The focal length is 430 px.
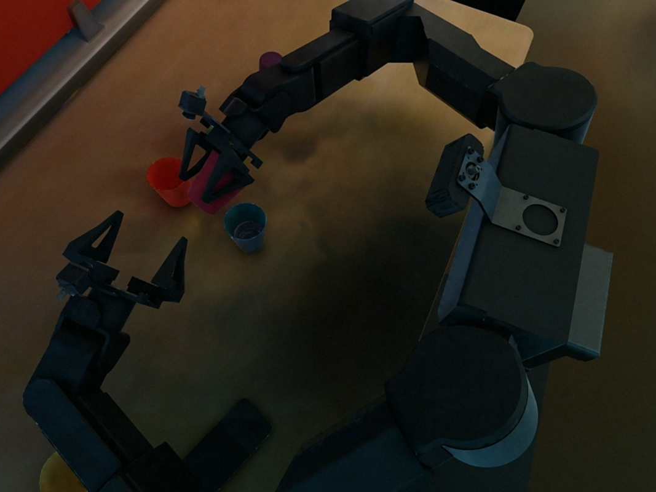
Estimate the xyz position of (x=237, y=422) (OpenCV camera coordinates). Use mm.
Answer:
(-147, 288, 710)

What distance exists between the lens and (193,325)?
0.783 meters

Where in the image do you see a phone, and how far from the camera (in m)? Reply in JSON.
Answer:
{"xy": [244, 432], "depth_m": 0.703}

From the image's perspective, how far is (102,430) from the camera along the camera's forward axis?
50.6cm

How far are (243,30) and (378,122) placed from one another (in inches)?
17.24

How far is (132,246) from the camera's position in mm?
844

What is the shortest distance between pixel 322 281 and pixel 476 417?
46.7 cm

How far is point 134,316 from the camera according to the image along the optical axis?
2.581 ft

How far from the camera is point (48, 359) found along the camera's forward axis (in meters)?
0.531

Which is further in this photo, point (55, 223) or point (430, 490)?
point (430, 490)

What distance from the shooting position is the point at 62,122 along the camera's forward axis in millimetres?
964

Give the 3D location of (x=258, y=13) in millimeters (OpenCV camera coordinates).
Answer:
(-181, -608, 1132)

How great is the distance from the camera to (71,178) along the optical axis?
904 mm

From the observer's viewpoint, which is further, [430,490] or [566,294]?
[430,490]

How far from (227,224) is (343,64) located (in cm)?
34.3

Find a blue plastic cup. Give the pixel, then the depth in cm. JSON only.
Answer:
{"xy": [249, 216], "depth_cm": 83.1}

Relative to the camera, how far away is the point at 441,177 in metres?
0.461

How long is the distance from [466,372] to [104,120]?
93.1 cm

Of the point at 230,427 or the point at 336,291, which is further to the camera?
the point at 336,291
